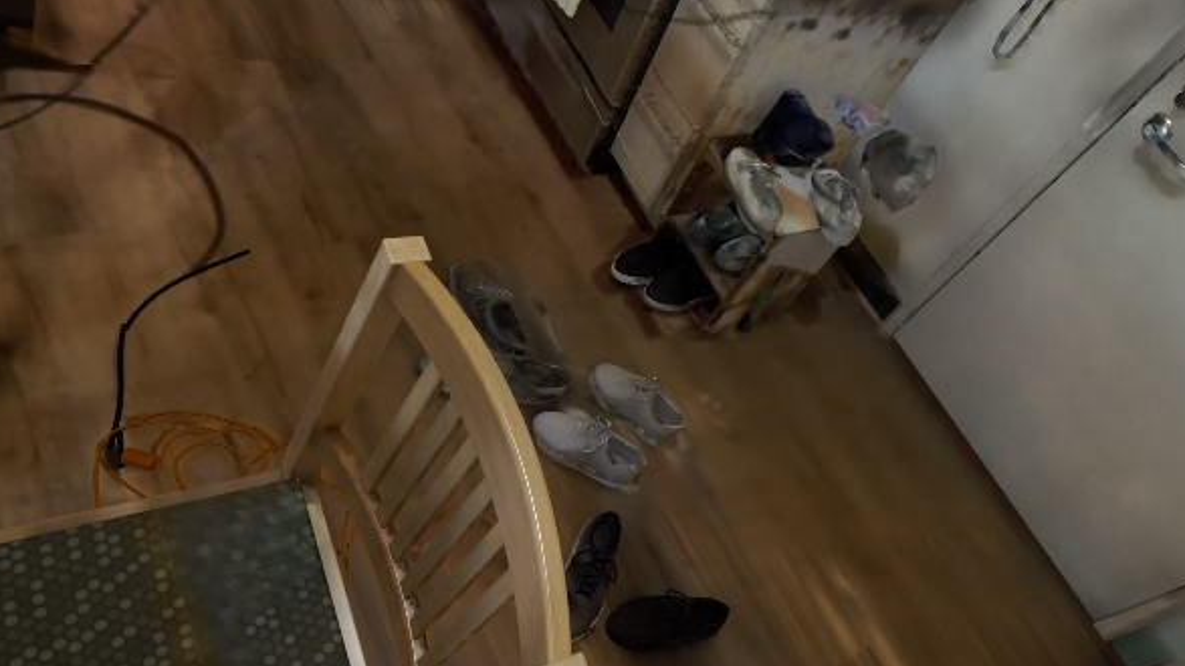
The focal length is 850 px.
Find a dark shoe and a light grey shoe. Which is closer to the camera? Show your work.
Dark shoe: at (642, 624), depth ≈ 160.6 cm
Light grey shoe: at (628, 406), depth ≈ 186.2 cm
Compare the depths: 160.6 < 186.2
Closer to the camera: dark shoe
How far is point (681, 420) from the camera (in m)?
1.880
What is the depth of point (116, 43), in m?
1.892
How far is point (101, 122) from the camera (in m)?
1.769
